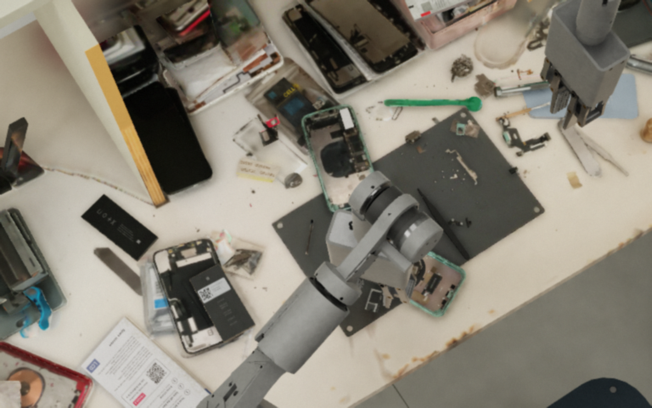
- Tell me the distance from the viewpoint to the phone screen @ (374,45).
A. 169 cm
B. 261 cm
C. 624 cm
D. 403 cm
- A
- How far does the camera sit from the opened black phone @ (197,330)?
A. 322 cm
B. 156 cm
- B
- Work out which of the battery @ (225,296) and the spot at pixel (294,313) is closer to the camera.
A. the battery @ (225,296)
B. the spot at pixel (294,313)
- B
